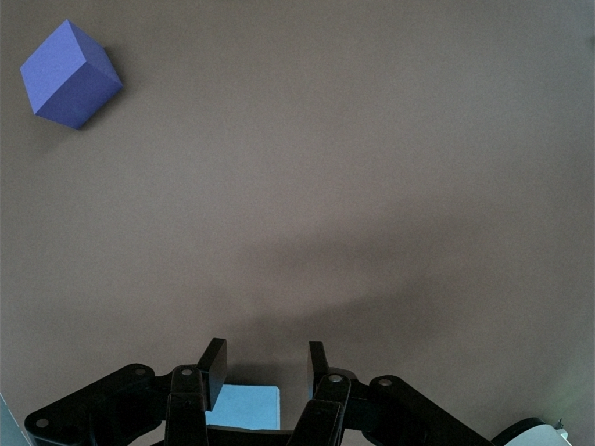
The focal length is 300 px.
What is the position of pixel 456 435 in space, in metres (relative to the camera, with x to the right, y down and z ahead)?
(0.046, 0.062, 0.064)

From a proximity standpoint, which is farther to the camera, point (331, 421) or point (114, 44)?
point (114, 44)

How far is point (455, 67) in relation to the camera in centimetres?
22.4

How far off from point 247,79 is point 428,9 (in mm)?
187

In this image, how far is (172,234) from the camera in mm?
226

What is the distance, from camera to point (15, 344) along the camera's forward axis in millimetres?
226

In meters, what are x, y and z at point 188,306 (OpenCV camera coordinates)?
(-0.088, 0.068, 0.229)

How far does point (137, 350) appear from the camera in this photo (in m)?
0.23

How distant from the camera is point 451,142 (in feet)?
0.75

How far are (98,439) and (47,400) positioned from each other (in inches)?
12.15

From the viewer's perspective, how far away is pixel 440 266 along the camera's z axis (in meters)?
0.23

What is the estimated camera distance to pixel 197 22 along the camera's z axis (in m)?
0.22

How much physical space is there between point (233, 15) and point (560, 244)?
1.281 ft

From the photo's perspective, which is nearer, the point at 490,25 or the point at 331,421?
the point at 331,421

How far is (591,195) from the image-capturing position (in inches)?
9.27

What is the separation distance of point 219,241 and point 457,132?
0.709ft
